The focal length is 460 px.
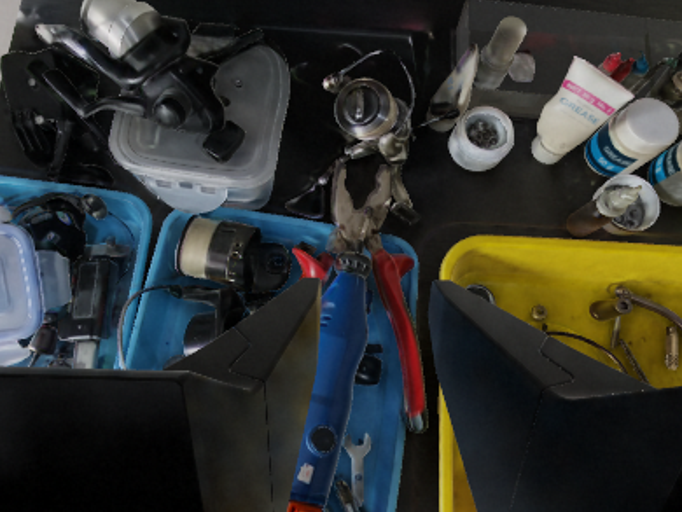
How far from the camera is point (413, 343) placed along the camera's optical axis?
31.6 centimetres

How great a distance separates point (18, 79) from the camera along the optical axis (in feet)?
1.253

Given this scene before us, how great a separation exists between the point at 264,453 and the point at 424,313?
1.041ft

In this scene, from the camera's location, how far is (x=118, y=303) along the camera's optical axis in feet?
1.157

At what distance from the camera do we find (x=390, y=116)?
32.6 cm

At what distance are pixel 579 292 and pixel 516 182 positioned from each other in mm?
106

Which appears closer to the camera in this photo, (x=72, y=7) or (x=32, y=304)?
(x=32, y=304)

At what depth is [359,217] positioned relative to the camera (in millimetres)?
342

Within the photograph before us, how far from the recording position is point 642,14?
467 mm

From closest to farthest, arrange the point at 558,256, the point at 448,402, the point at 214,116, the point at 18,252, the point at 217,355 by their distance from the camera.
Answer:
the point at 217,355, the point at 448,402, the point at 214,116, the point at 18,252, the point at 558,256

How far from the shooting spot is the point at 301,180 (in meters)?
0.394

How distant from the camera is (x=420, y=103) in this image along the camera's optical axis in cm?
42.3

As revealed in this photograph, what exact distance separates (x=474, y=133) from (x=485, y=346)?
35.0 centimetres

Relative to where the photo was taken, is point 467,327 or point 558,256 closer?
point 467,327

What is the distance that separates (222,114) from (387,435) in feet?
0.800

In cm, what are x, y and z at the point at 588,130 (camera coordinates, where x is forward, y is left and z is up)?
(37.2, -19.4, 9.8)

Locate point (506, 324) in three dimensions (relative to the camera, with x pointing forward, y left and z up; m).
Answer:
(0.080, -0.029, -0.012)
